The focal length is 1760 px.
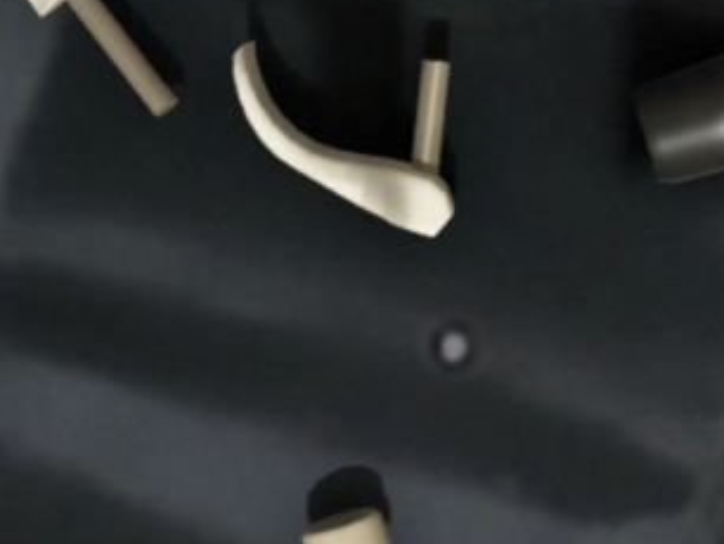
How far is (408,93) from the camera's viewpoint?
253mm

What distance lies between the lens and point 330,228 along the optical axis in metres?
0.26

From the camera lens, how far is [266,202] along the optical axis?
0.26m

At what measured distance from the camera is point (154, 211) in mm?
256

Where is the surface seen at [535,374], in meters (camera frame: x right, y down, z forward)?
(0.025, 0.015, 0.255)

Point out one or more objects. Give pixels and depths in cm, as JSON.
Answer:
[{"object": "dark grey cap", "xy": [708, 121], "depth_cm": 23.5}, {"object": "cream stepped cylinder", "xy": [360, 530], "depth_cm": 24.7}]

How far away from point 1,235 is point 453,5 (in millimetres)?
73

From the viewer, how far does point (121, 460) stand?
26.0cm

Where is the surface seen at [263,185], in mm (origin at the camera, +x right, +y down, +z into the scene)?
(-14, -12, 255)

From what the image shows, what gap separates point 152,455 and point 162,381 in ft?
0.04

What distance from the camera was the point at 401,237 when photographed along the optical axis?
25.5 centimetres

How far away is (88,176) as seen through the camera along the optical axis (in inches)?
10.10

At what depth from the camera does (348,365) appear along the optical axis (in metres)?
0.26
